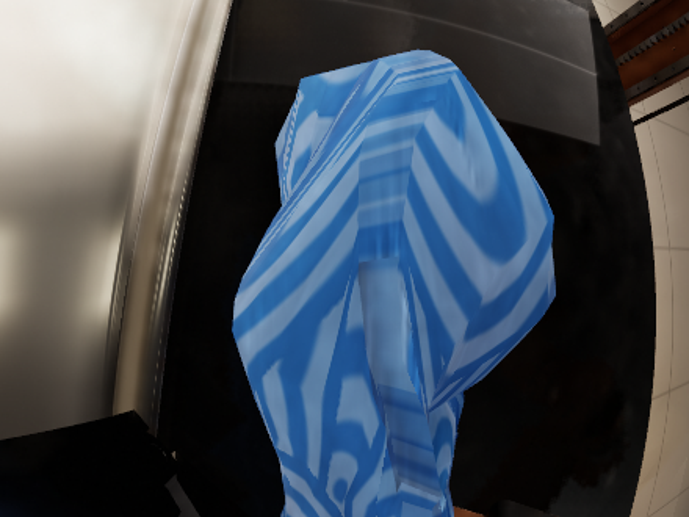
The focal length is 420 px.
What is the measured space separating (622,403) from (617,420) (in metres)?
0.011

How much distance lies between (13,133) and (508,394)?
25.0 cm

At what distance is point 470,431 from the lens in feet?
0.573

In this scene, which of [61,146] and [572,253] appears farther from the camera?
[572,253]

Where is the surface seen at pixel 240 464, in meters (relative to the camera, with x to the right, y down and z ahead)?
(-0.038, 0.080, 0.144)

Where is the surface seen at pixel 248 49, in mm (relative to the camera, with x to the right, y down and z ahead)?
(-40, -92, 163)

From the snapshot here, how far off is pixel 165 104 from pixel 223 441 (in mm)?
133

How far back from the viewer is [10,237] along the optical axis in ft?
0.407

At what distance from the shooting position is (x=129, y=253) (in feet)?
0.450

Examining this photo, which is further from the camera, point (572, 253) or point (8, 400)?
point (572, 253)

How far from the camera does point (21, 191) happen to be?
12.7cm

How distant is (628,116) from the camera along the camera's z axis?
0.789ft

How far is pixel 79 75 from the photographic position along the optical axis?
0.138 metres

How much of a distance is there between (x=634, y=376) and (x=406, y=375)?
0.881ft

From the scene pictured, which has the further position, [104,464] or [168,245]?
[168,245]

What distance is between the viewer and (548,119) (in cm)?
21.1

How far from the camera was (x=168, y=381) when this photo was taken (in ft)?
0.459
